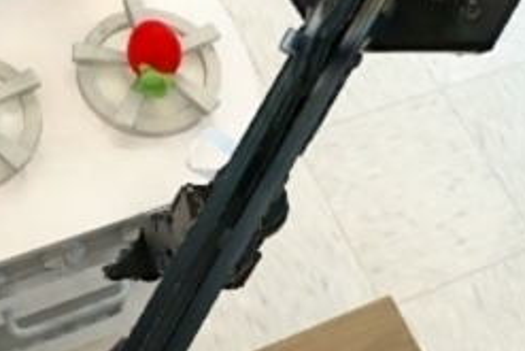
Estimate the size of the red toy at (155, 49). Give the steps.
True size ≈ 6.7 cm
Edge pixels: (155, 19), (155, 97)
Apparent size = 97 - 19 = 78 px
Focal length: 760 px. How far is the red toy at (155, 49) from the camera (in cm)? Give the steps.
Depth = focal length * true size / apparent size = 760 * 6.7 / 78 = 65.3 cm
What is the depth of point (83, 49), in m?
0.669
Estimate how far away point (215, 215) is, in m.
0.261
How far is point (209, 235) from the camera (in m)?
0.261
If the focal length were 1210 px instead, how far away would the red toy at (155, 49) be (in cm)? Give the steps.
Depth = focal length * true size / apparent size = 1210 * 6.7 / 78 = 103.9 cm
